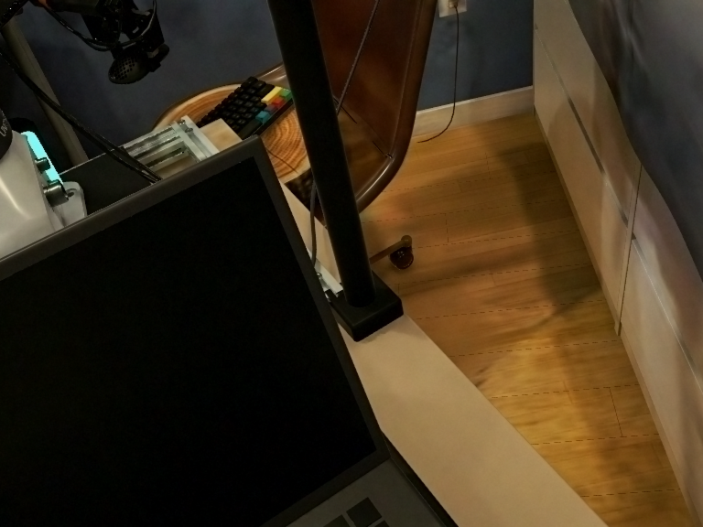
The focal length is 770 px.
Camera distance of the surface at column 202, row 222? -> The distance from the camera to the surface at column 202, row 222 comes out to 0.38 meters.
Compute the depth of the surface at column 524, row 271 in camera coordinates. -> The camera is separated from the surface at column 524, row 271 by 1.76 meters.
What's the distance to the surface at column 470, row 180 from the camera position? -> The camera sees the surface at column 470, row 180 at a depth of 2.02 meters.
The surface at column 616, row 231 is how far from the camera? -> Measured from the camera, the surface at column 616, row 231 is 1.49 meters away.
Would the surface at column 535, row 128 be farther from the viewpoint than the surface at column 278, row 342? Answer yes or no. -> Yes.
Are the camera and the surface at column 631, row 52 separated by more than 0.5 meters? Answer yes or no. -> Yes.
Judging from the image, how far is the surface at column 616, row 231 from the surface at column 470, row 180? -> A straight line from the surface at column 616, row 231 to the surface at column 470, row 180 would be 0.59 meters long.
